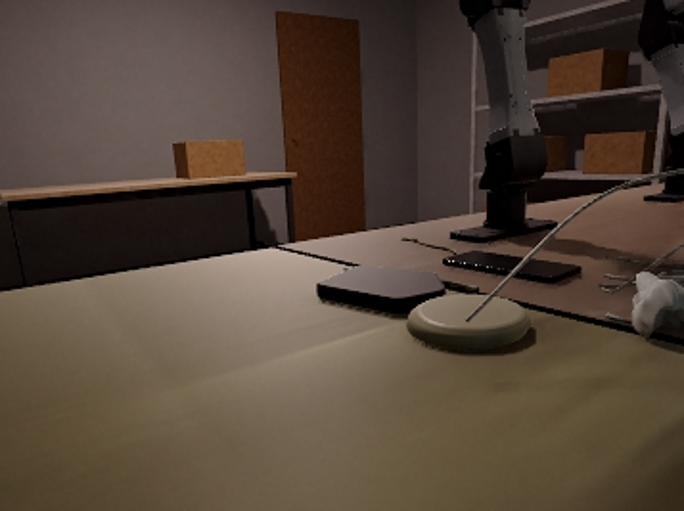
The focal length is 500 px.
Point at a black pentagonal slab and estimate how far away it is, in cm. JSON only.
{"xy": [345, 288], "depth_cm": 51.2}
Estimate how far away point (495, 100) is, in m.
0.784
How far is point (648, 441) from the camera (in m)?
0.259
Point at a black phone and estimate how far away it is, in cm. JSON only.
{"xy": [502, 268], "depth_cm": 57.8}
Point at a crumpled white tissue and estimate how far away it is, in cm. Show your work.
Position in the image: (648, 311)
Edge pixels: (643, 334), (670, 279)
Span in pixels = √((670 - 643)² + (334 - 279)²) = 61 px
True span ≈ 4.7 cm
Depth = focal length · true span / span in pixels = 500 · 4.7 / 61 = 38.5 cm
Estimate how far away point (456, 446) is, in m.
0.263
